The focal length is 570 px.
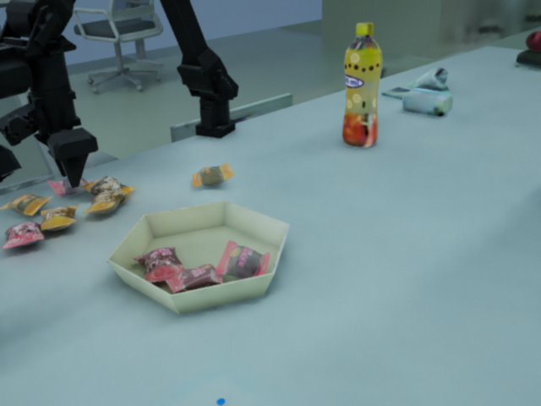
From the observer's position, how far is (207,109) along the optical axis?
112.2 cm

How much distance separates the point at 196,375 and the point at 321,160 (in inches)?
22.35

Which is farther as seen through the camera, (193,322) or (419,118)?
(419,118)

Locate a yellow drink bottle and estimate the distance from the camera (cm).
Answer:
[363,99], 103.5 cm

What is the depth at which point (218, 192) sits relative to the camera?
910 millimetres

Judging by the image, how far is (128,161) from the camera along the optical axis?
3.438 feet

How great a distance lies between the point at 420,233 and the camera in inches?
30.36

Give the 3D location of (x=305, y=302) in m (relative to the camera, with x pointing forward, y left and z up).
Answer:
(0.635, -0.039, -0.111)

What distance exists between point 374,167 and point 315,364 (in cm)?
51.0

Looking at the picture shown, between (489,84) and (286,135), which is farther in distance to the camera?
(489,84)

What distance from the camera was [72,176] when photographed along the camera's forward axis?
0.876 metres

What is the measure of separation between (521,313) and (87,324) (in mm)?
465

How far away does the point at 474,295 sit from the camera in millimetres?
637

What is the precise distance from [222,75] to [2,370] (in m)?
0.695

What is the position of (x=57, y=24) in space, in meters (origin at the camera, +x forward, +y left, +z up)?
(0.788, 0.295, 0.248)

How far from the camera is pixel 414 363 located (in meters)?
0.542

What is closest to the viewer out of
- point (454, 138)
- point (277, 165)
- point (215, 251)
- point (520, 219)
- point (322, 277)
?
point (322, 277)

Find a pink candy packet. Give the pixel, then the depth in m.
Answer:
[209,272], 0.635 m

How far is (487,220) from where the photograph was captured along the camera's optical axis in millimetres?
799

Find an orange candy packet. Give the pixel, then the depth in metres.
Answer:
(19, 205), 0.839 metres
